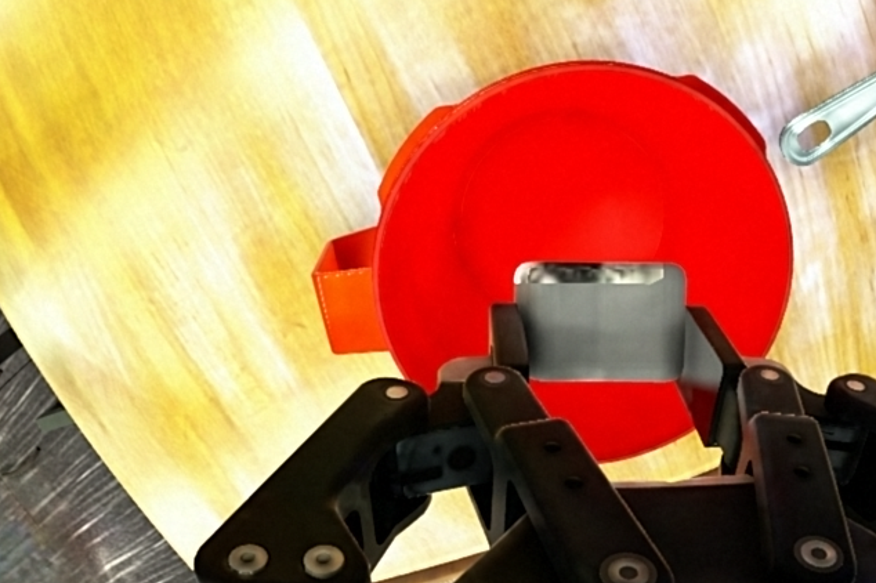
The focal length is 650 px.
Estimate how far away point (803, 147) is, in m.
0.261
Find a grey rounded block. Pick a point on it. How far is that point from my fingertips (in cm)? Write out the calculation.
Where the fingertips would meet: at (596, 334), depth: about 17.1 cm
Grey rounded block: at (643, 299), depth: about 15.5 cm
Forward = object depth - fingertip depth = 15.5 - 17.1 = -1.6 cm
Right of the fingertips: about 0.9 cm
Down from the fingertips: about -1.0 cm
Straight-line distance = sqrt(forward^2 + right^2 + down^2) = sqrt((-1.6)^2 + 0.9^2 + (-1.0)^2) = 2.1 cm
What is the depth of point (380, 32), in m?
0.247
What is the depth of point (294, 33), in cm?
24.7
